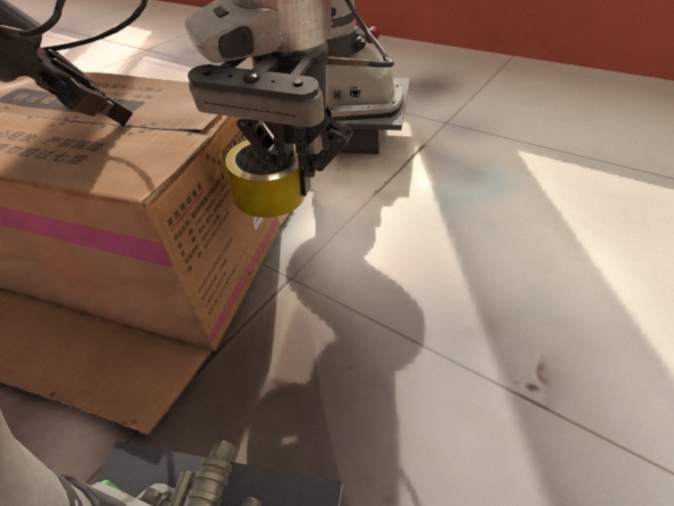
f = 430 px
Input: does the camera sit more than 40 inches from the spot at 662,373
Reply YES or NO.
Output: NO
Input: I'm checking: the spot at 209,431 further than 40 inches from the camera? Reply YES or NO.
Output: NO
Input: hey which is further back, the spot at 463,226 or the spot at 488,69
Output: the spot at 488,69
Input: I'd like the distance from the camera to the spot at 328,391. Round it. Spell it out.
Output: twenty-two inches
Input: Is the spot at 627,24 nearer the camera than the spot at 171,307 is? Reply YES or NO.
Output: NO
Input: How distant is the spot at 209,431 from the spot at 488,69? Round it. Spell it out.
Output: forty-eight inches
